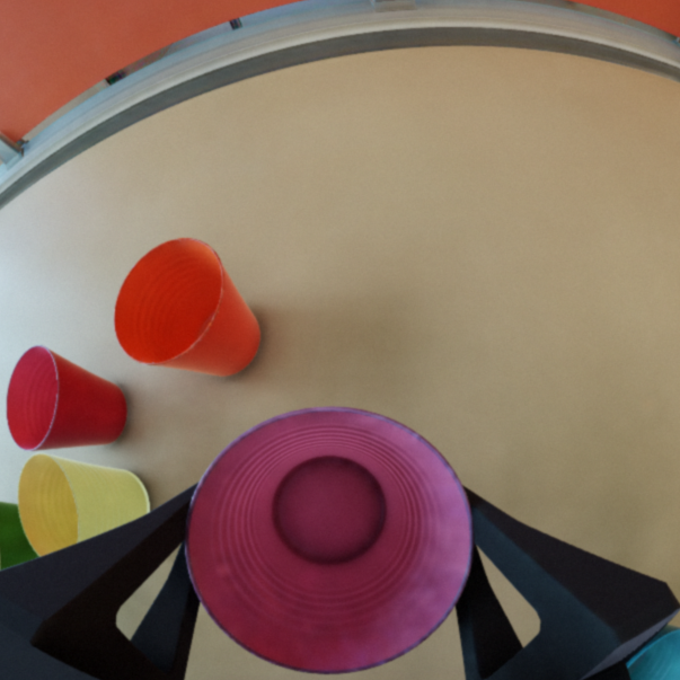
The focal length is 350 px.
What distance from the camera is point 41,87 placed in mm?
290

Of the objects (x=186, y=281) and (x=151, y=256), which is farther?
(x=186, y=281)

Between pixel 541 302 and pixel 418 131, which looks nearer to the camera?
pixel 541 302

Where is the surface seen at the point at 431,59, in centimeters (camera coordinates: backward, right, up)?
(-32.9, 12.2, 35.2)

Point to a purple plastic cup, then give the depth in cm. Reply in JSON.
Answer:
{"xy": [267, 533], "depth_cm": 13.3}

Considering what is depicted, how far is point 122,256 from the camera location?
0.300m

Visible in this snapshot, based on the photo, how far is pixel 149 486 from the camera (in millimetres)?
227

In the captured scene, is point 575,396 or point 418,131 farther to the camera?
point 418,131

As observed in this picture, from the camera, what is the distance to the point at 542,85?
29.6cm

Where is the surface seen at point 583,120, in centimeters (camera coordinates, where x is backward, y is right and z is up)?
(-27.3, 28.2, 24.8)

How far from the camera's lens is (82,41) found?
0.843ft

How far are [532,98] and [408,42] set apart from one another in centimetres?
19.5

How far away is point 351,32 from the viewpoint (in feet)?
1.087

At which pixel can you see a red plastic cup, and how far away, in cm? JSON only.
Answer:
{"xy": [180, 289], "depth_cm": 22.1}

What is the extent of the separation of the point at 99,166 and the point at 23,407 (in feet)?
1.192

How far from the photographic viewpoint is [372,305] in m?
0.244

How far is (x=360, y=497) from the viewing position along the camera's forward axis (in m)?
0.155

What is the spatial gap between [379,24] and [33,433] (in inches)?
22.84

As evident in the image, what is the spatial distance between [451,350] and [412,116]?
0.792ft
